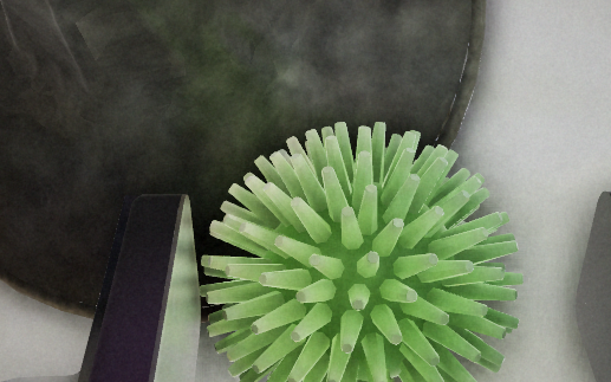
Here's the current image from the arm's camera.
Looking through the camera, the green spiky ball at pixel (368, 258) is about 0.10 m away.
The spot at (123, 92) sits 0.12 m from the camera.
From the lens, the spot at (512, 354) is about 0.14 m away.
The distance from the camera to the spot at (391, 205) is 0.11 m.
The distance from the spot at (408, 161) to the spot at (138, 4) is 0.04 m.
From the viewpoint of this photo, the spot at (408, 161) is 0.11 m away.
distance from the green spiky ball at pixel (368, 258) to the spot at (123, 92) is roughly 0.04 m
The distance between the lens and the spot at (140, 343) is 0.09 m.
